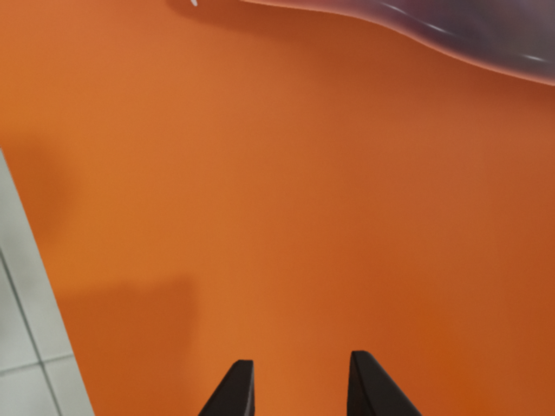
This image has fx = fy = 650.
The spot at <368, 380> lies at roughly 9 centimeters from the camera.
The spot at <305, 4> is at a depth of 16 centimeters.
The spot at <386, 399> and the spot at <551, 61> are 11 centimeters apart.
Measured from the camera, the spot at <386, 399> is 9 centimeters away.
